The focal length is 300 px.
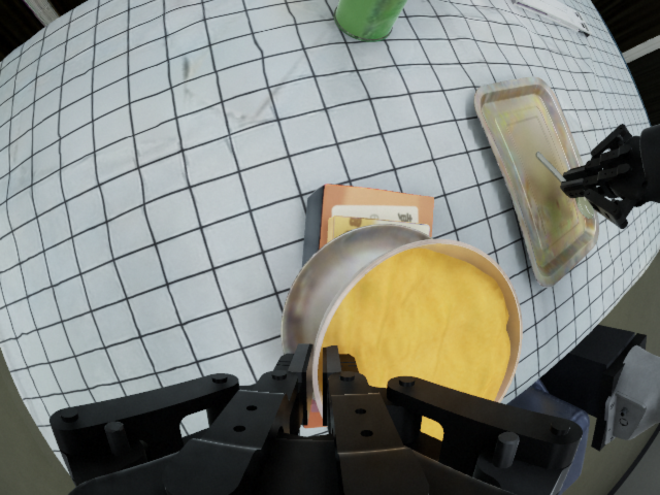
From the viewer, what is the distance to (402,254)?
0.442ft

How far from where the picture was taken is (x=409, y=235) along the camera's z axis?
0.656 feet

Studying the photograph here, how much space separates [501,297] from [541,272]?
0.736 ft

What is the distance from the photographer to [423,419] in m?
0.14

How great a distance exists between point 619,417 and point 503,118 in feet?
1.99

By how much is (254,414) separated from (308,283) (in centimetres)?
13.4

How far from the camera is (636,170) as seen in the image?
17.6 cm

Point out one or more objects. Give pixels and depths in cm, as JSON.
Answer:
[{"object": "long flat white slab", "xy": [566, 20], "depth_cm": 33.7}]

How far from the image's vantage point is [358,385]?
0.08 metres

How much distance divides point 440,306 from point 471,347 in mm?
33

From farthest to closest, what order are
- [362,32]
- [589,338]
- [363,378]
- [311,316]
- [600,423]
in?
[589,338] > [600,423] > [362,32] > [311,316] > [363,378]

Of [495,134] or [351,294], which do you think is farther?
[495,134]

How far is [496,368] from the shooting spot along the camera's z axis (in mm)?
139

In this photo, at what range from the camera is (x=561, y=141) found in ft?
1.06

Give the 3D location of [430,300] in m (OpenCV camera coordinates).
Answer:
(0.050, 0.026, 0.142)

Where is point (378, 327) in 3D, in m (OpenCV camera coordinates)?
(0.022, 0.036, 0.131)

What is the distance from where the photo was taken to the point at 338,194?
219mm

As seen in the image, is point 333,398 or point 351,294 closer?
point 333,398
